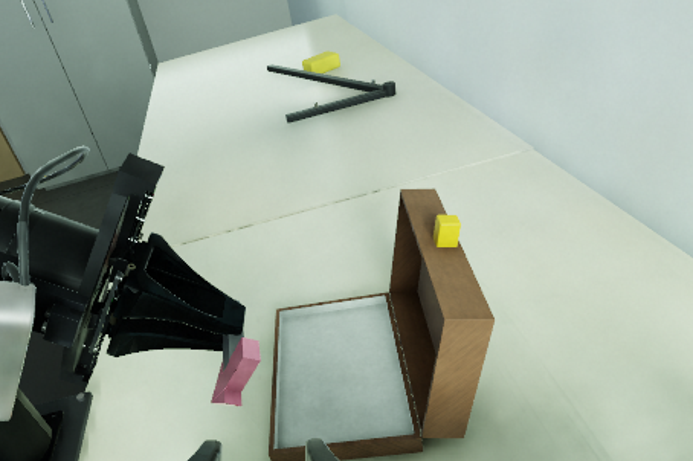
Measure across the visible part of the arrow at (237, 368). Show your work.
Real span: about 3.8 cm
Endpoints: (231, 405), (244, 336)
Apparent span = sqrt((244 - 231)^2 + (405 - 336)^2) = 70 px
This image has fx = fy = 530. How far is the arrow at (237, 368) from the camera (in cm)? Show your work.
Depth = focal length * real span / apparent span = 530 * 3.8 / 70 = 28.8 cm
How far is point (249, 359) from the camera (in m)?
0.28
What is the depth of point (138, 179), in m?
0.26
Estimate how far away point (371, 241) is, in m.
0.75
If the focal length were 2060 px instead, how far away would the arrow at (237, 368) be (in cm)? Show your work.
Depth = focal length * real span / apparent span = 2060 * 3.8 / 70 = 111.8 cm
